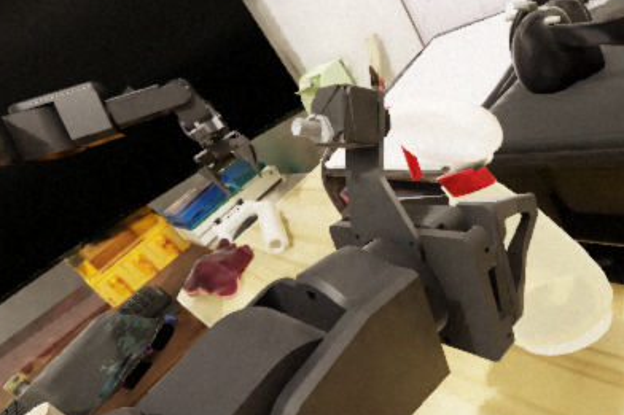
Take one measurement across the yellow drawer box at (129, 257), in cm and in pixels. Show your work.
True size ≈ 17.0 cm
Edge pixels: (107, 230), (148, 279)
Apparent size = sqrt((148 - 107)^2 + (279 - 230)^2) = 64 px
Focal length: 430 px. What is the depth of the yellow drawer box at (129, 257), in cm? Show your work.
Distance = focal length * true size / apparent size = 430 * 17.0 / 64 = 114.2 cm
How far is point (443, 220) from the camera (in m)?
0.203
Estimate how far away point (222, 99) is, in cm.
104.3
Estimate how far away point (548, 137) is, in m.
0.344
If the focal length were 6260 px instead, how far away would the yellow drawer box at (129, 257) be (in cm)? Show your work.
Distance = focal length * true size / apparent size = 6260 * 17.0 / 64 = 1662.8 cm
